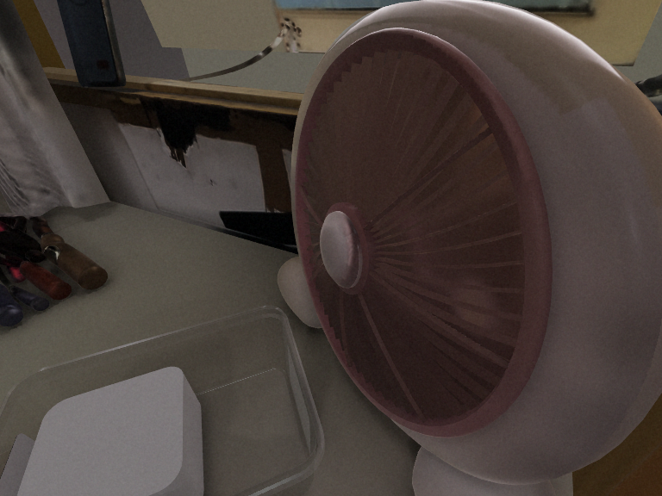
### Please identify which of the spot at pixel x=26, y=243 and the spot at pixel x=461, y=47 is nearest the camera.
the spot at pixel x=461, y=47

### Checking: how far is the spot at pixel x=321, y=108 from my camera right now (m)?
0.221 meters

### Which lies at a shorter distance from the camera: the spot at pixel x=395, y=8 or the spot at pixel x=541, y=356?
the spot at pixel x=541, y=356

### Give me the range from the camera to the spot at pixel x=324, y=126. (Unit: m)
0.214 meters

